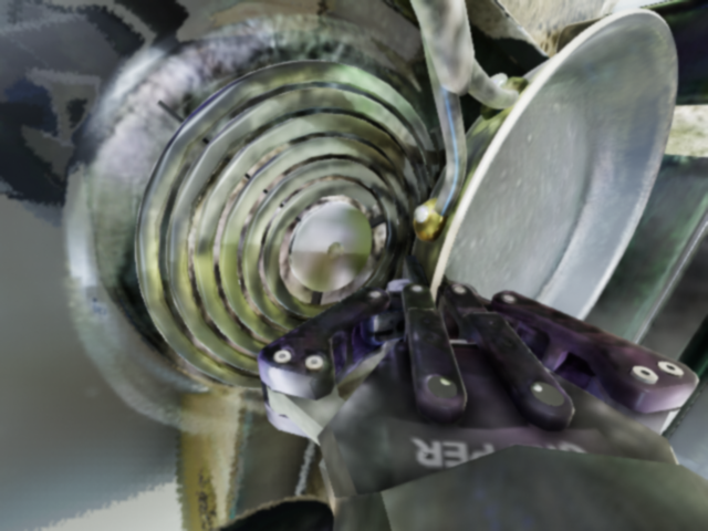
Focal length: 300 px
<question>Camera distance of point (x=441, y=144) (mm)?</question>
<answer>That's 169 mm.</answer>
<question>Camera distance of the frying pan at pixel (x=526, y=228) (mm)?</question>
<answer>That's 244 mm.</answer>
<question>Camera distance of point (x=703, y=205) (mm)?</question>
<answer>That's 326 mm.</answer>
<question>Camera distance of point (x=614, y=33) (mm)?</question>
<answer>That's 149 mm.</answer>
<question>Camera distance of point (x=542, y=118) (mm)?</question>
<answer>That's 198 mm.</answer>
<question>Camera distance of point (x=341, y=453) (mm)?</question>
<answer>That's 64 mm.</answer>
